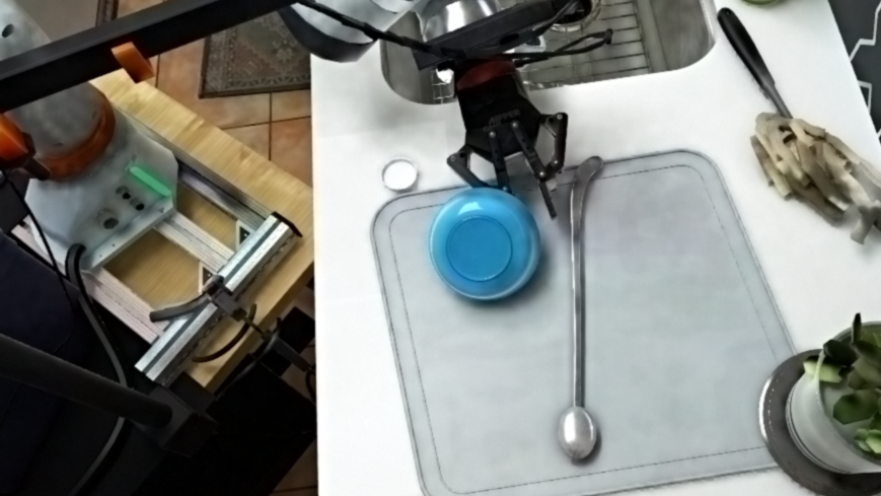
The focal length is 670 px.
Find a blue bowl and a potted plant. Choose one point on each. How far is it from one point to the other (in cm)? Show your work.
Blue bowl: at (488, 221), depth: about 66.2 cm
Potted plant: at (874, 392), depth: about 51.7 cm
Gap across the image: about 33.9 cm
Depth gap = 66.2 - 51.7 = 14.5 cm
Distance = sqrt(gap across the image^2 + depth gap^2) = sqrt(33.9^2 + 14.5^2) = 36.9 cm
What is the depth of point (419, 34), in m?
1.129
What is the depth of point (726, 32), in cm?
80.6
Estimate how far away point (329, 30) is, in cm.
66.2
